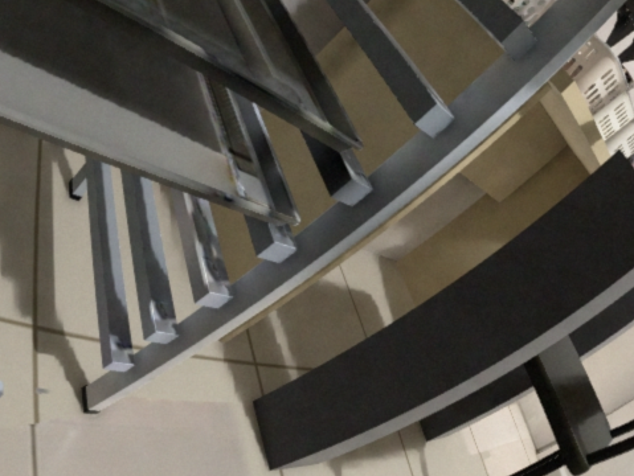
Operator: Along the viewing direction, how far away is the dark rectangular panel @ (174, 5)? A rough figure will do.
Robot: 37 centimeters
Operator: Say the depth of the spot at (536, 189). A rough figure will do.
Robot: 161 centimeters
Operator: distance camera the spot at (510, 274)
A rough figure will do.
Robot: 72 centimeters
